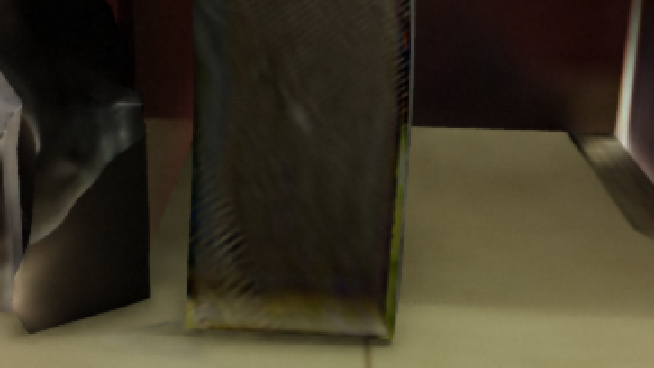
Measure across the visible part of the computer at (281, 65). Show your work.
Real size ≈ 17.5 cm
Endpoints: (192, 65), (413, 66)
Size in the image = √((413 - 192)² + (66 - 65)²) = 221 px
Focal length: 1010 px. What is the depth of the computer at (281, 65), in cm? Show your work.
Depth = focal length · real size / size in the image = 1010 · 17.5 / 221 = 80.0 cm
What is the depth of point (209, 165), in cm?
83.7
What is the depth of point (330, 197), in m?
0.827
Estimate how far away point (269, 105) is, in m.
0.818
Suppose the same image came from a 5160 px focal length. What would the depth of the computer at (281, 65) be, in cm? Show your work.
Depth = focal length · real size / size in the image = 5160 · 17.5 / 221 = 408.6 cm
